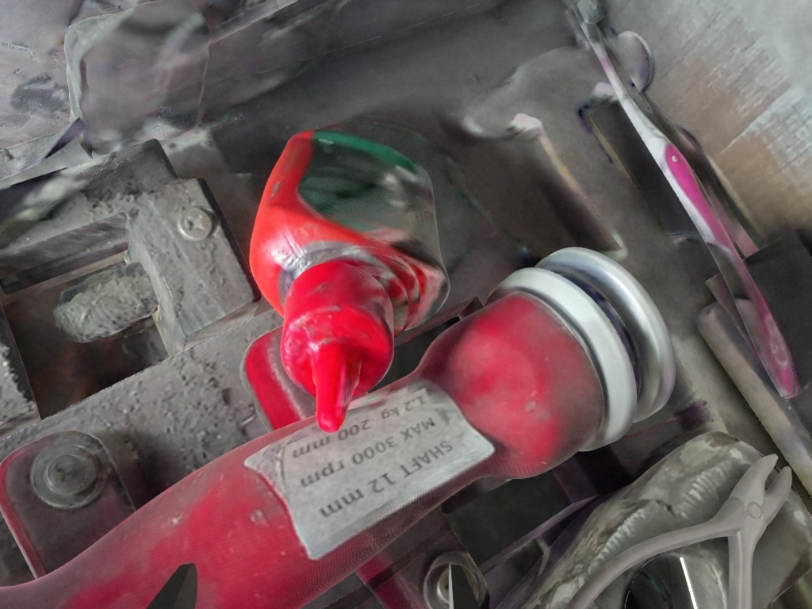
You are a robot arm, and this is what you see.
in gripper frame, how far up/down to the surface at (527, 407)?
The gripper's vertical error to the surface at (527, 407), expressed in its own frame, is 2.2 centimetres down.
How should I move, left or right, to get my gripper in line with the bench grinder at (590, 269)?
Right, judging by the image.
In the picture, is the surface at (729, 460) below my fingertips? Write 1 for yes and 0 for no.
0.
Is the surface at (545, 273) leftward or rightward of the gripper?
From what I can see, right.
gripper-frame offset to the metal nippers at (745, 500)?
You'd move 10.7 centimetres right, 5.9 centimetres down and 8.5 centimetres forward.
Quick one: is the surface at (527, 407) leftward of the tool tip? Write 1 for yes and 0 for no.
0
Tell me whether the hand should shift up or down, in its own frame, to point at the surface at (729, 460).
In the tool frame, pointing straight at the surface at (729, 460) requires the gripper to move down.
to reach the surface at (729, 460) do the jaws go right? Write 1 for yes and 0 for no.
1
